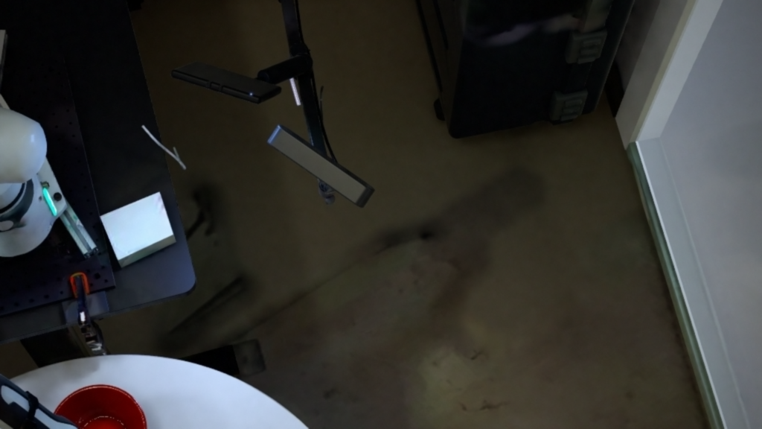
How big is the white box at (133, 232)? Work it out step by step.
Actual size ≈ 10.4 cm
Opposite edges: (110, 242), (168, 218)
Size in the image = √((168 - 110)² + (242 - 218)²) = 63 px
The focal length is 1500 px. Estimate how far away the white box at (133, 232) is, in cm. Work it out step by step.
Distance = focal length · actual size / size in the image = 1500 · 10.4 / 63 = 247.6 cm
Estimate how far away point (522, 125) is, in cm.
351.2
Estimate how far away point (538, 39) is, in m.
3.12
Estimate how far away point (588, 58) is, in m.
3.19
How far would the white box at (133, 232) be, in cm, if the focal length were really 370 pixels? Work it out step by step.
Distance = focal length · actual size / size in the image = 370 · 10.4 / 63 = 61.1 cm
